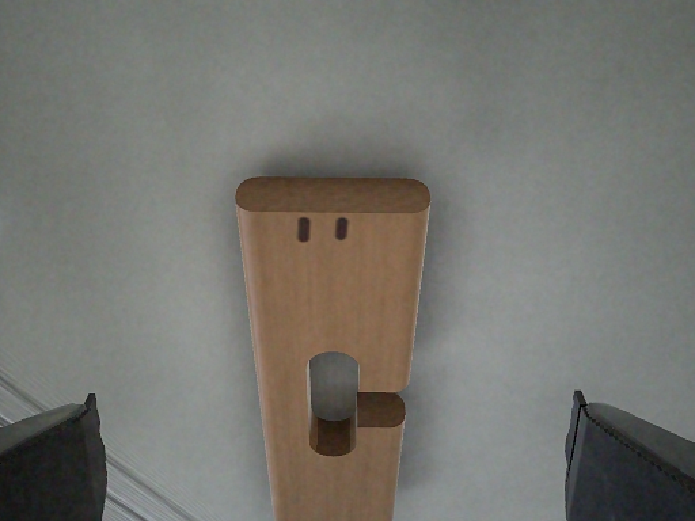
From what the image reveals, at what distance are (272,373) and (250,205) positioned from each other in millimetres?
36

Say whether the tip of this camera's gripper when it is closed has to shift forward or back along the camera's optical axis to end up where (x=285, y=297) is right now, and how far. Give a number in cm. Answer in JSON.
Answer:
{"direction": "forward", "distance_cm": 1.8}

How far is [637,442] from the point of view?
67 mm

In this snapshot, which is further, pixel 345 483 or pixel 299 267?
pixel 345 483

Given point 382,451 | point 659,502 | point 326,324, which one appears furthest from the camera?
point 382,451

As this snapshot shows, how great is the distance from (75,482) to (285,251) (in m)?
0.041

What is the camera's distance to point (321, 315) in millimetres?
109

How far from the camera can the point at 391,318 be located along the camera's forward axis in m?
0.109

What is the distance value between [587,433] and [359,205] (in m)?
0.042

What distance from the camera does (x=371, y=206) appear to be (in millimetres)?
96

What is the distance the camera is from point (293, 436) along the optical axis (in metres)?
0.132

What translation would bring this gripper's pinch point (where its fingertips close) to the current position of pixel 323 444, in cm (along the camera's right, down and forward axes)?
(-0.3, 1.3, 4.9)

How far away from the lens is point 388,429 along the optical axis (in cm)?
13.0

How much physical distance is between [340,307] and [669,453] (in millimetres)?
55

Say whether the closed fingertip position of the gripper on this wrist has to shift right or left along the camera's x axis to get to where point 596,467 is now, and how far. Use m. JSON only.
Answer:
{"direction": "right", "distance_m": 0.030}

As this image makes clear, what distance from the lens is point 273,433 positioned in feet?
0.431

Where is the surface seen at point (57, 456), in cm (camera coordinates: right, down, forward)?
(-3.2, 2.1, 7.5)

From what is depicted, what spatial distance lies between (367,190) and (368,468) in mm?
66

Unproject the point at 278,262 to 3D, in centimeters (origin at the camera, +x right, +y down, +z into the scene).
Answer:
(-1.0, 0.0, 10.1)

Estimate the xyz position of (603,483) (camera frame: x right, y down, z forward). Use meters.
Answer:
(0.027, 0.024, 0.074)

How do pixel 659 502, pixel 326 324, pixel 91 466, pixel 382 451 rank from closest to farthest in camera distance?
pixel 659 502, pixel 91 466, pixel 326 324, pixel 382 451

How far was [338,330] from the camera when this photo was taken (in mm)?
111

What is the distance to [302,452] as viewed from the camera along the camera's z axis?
13.5cm

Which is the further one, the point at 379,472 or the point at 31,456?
the point at 379,472

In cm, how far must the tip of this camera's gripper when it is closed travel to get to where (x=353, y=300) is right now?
2.5

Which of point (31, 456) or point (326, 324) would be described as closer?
point (31, 456)
